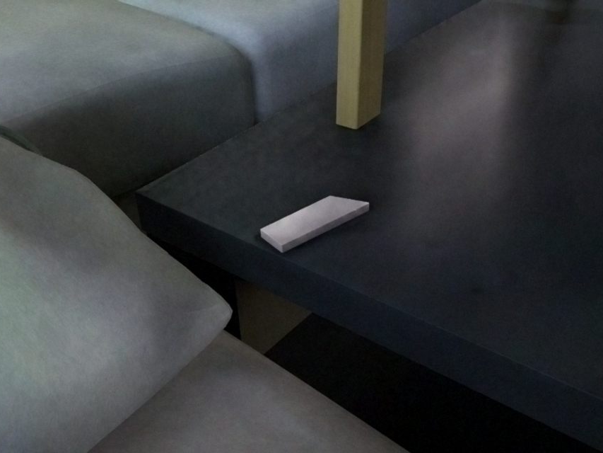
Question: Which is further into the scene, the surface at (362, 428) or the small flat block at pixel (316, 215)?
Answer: The small flat block at pixel (316, 215).

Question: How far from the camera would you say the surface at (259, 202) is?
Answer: ~0.57 m.

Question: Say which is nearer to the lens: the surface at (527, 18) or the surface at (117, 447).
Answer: The surface at (117, 447).

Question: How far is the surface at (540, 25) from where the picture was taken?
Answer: ~0.89 m.

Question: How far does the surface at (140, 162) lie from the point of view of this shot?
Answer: ~0.82 m.

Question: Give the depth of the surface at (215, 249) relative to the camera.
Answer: ~0.56 m.

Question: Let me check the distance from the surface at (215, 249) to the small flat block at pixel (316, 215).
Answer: ~0.08 m.

